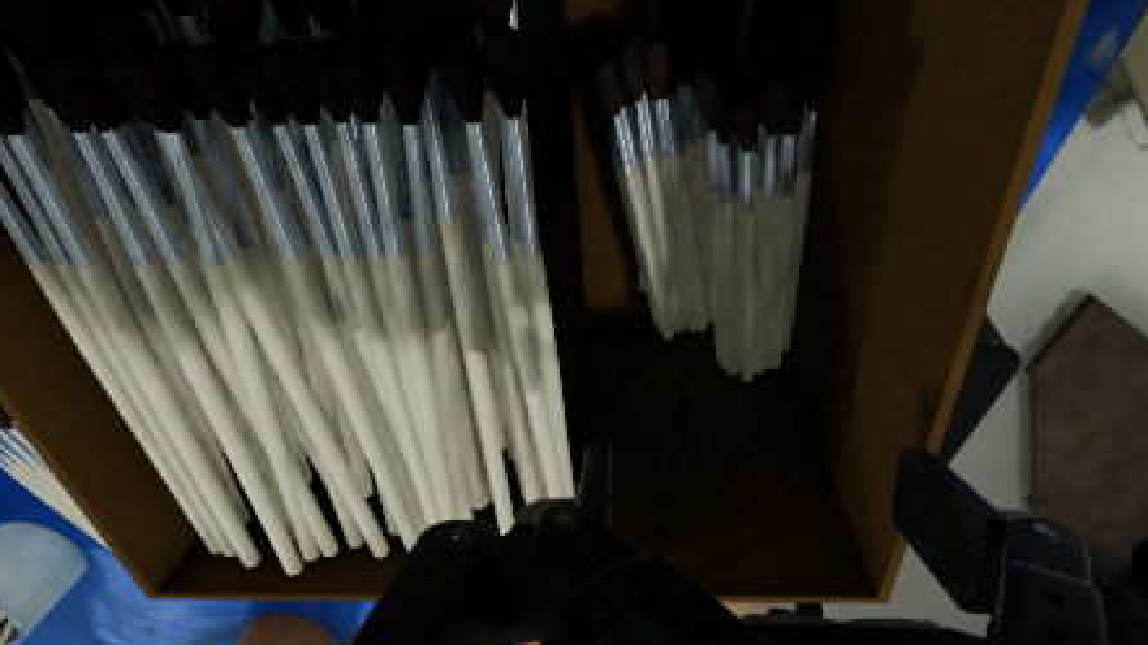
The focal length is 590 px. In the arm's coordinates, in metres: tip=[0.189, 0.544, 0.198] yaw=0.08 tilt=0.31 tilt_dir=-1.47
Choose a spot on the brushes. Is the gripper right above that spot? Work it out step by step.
Brushes: pixel (410, 219)
Spot straight below the gripper: (690, 219)
Error right in the image ~ -0.099 m
Error up in the image ~ 0.052 m
Image right, in the arm's axes = (cos(yaw), sin(yaw)) = (cos(0.08), sin(0.08)) = (0.997, 0.080)
Image up, in the arm's axes = (-sin(yaw), cos(yaw)) = (-0.080, 0.997)
Move = error right * image right + error up * image up = -0.099 * (0.997, 0.080) + 0.052 * (-0.080, 0.997) = (-0.103, 0.044) m
Target = tip + move = (0.189, 0.544) + (-0.103, 0.044) = (0.086, 0.588) m
Distance to move = sqrt((-0.103)**2 + 0.044**2) = 0.112 m
Lined up (within 0.02 m)? 0.112 >= 0.02, so no
